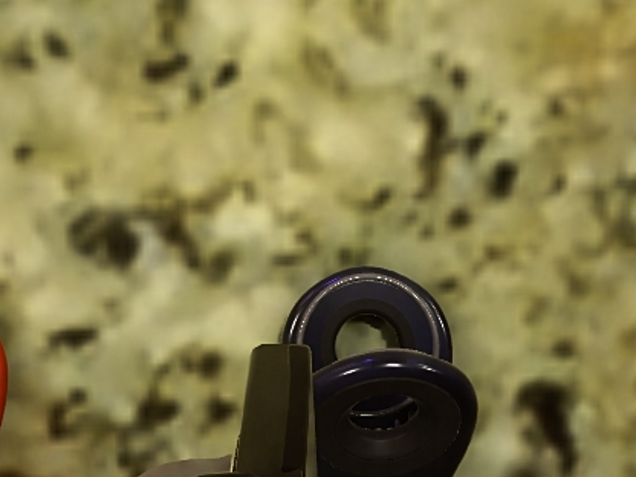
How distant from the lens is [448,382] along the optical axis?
210 millimetres

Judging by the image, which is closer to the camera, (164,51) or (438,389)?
(438,389)

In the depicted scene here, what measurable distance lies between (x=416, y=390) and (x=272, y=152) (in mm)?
58

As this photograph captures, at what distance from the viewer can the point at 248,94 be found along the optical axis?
0.239 m

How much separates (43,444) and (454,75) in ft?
0.354

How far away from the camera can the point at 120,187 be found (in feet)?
0.789

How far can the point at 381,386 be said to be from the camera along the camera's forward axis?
8.19 inches

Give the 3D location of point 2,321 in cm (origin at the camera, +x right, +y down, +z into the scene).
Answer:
(-6.1, 1.6, 24.4)

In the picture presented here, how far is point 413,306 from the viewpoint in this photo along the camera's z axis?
24.2 centimetres

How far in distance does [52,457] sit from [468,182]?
9.8cm

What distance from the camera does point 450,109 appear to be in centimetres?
24.2

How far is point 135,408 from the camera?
249 millimetres

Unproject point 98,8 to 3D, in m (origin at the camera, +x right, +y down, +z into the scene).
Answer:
(-0.040, -0.042, 0.234)

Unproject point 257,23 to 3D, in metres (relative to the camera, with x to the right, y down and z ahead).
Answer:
(-0.011, -0.040, 0.236)

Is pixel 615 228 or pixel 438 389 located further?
pixel 615 228

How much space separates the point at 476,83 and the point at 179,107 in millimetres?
57

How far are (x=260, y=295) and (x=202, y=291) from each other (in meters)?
0.011

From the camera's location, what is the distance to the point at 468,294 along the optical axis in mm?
250

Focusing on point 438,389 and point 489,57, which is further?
point 489,57

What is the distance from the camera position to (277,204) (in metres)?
0.243

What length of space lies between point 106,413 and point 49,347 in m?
0.017
